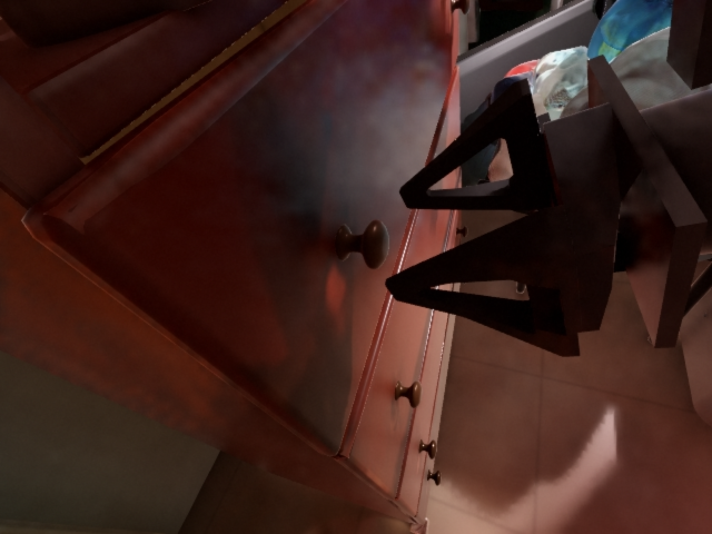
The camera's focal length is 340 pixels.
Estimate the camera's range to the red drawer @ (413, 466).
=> Approx. 49.1cm.
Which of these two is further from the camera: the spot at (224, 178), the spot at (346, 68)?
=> The spot at (346, 68).
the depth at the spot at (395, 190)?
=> Approx. 29.1cm.
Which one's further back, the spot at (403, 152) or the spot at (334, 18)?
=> The spot at (403, 152).
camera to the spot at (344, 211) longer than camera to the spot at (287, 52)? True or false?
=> True.
